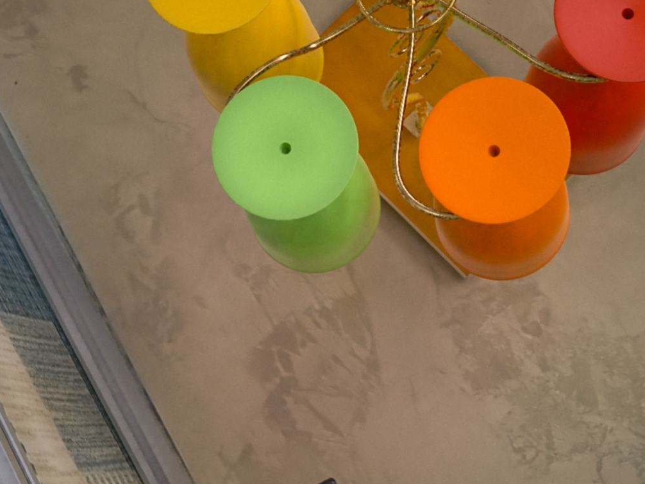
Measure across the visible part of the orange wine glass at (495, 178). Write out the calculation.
True span ≈ 6.9 cm
Endpoints: (423, 178), (564, 178)
Span in the image = 564 − 423 = 141 px
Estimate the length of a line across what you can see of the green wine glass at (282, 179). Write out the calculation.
True span ≈ 6.9 cm
Endpoints: (230, 198), (358, 153)
Span in the image = √((358 − 230)² + (198 − 153)²) = 136 px
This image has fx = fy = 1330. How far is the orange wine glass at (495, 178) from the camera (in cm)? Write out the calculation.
Distance = focal length × true span / span in the image = 1330 × 6.9 / 141 = 65.1 cm
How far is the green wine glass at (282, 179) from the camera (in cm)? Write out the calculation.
Distance = focal length × true span / span in the image = 1330 × 6.9 / 136 = 67.5 cm
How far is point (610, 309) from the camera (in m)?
0.980
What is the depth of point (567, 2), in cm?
67.8
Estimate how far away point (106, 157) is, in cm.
104.5
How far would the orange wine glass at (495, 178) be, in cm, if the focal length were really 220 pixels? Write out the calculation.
Distance = focal length × true span / span in the image = 220 × 6.9 / 141 = 10.8 cm
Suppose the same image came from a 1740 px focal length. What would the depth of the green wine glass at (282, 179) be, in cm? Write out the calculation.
Distance = focal length × true span / span in the image = 1740 × 6.9 / 136 = 88.3 cm
